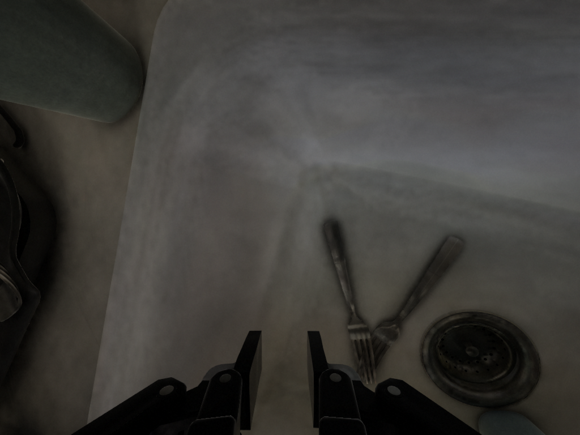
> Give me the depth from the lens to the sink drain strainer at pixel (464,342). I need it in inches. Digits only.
11.1
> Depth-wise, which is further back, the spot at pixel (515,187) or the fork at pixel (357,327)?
fork at pixel (357,327)
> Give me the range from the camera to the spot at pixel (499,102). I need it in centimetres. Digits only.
9.3
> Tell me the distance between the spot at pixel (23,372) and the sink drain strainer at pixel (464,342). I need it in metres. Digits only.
0.467
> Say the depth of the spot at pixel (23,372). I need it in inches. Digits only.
8.1
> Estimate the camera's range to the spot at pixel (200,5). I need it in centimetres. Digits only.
11.3
